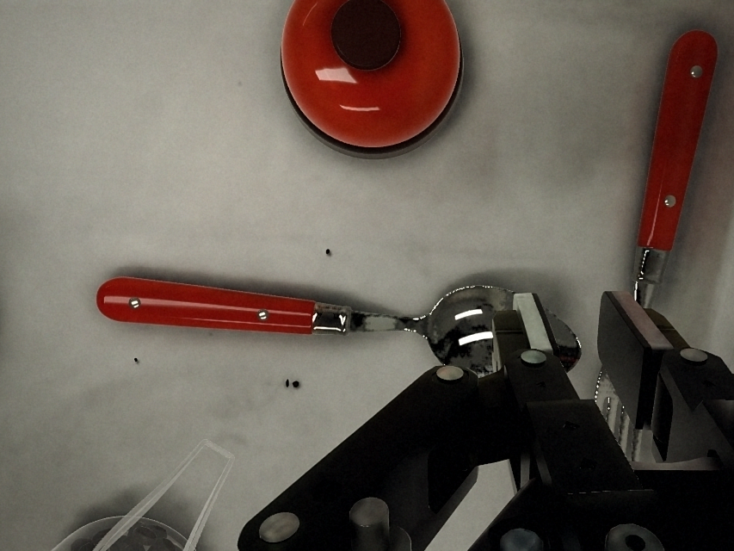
Going 5cm along the direction the fingers point: short of the fork @ [693, 46] still? Answer: yes
how far ahead of the gripper tips is the red dome along its axis
Roughly is fine. Answer: 5cm along the approach axis.
What distance along the pointing axis separates the jaws from the spoon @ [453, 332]? Roughly is fine. Answer: Still 6cm.
In the wrist cam, what up/down offset separates the end effector's pointing axis from the spoon? Roughly is fine. Answer: Go 3cm down.
